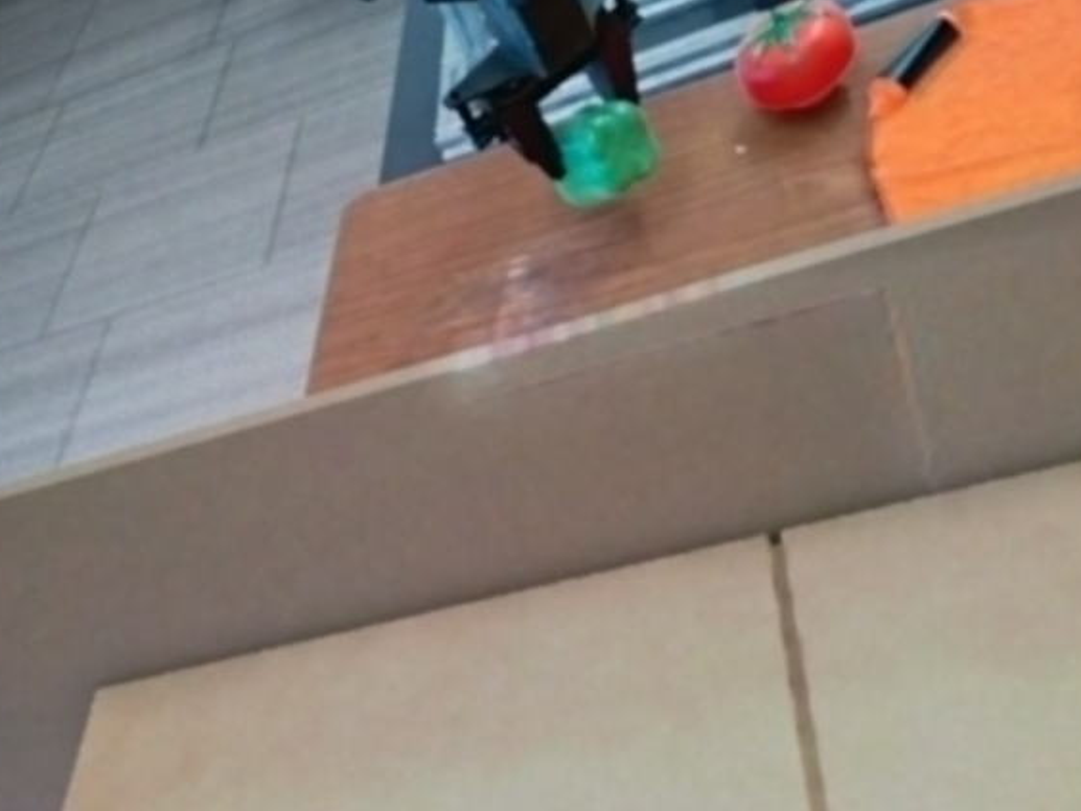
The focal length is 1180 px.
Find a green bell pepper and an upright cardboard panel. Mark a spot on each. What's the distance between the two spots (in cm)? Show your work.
Green bell pepper: at (597, 139), depth ≈ 53.2 cm
Upright cardboard panel: at (322, 522), depth ≈ 35.1 cm
Offset in the image plane ≈ 18.5 cm
Depth offset = 53.2 - 35.1 = 18.1 cm
Total distance = √(offset in the image plane² + depth offset²) = √(18.5² + 18.1²) = 25.9 cm
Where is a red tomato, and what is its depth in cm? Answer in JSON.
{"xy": [796, 31], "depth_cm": 55.9}
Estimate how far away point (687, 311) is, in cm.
28.6
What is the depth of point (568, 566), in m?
0.380
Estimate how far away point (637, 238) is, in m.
0.577
